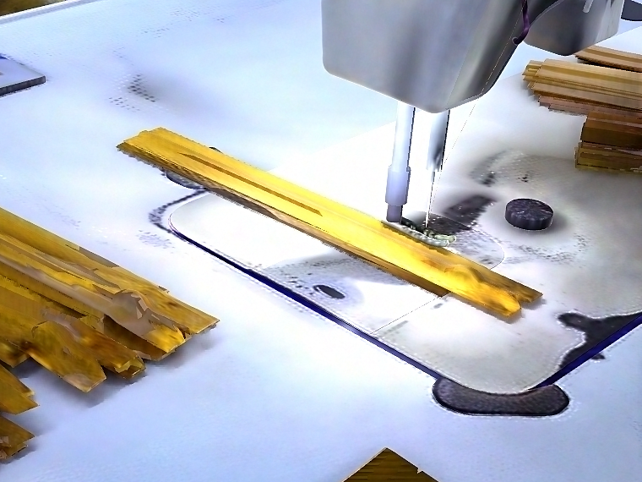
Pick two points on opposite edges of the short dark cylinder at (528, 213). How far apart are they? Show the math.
Real size ≈ 2.0 cm
Endpoints: (506, 209), (552, 219)
Apparent size = √((552 - 506)² + (219 - 209)²) = 47 px
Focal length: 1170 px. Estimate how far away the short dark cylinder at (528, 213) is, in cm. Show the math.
Distance from the camera = focal length × real size / apparent size = 1170 × 2.0 / 47 = 49.8 cm
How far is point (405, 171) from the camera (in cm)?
48.2
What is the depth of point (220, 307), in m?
0.447
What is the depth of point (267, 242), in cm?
49.0
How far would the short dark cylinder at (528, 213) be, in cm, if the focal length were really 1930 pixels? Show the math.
Distance from the camera = focal length × real size / apparent size = 1930 × 2.0 / 47 = 82.1 cm
